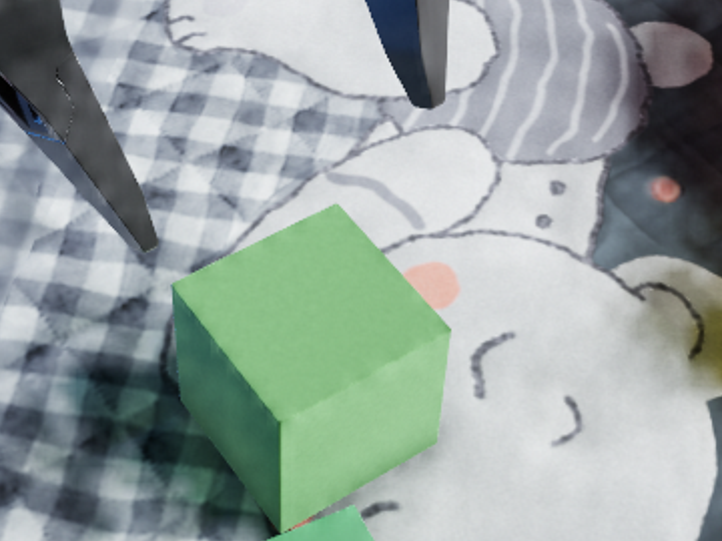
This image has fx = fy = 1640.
Q: Pixel (81, 9) is it farther from camera than pixel (273, 419)?
(1) Yes (2) No
A: 1
Q: What distance separates pixel (478, 169) from the camera?
(1) 0.261 m (2) 0.136 m (3) 0.500 m (4) 0.071 m
A: 3
Q: Would you say pixel (558, 31) or pixel (101, 209) is farther from the camera?
(1) pixel (101, 209) (2) pixel (558, 31)
A: 2
Q: Find the distance between the green cube near (335, 349) and the camera.
(1) 0.224 m (2) 0.393 m
A: 2
Q: Distance between the green cube near (335, 349) and pixel (442, 115) please
(1) 0.143 m (2) 0.236 m
A: 1
Q: Pixel (67, 81) is how far from the camera?
(1) 0.344 m (2) 0.088 m (3) 0.044 m (4) 0.174 m
A: 1
Q: How far does pixel (442, 115) lie from the point of view of this shot?
(1) 0.515 m (2) 1.075 m
A: 1
Q: Using depth, how far is pixel (101, 209) from pixel (67, 81)?
(1) 0.021 m (2) 0.037 m
A: 2
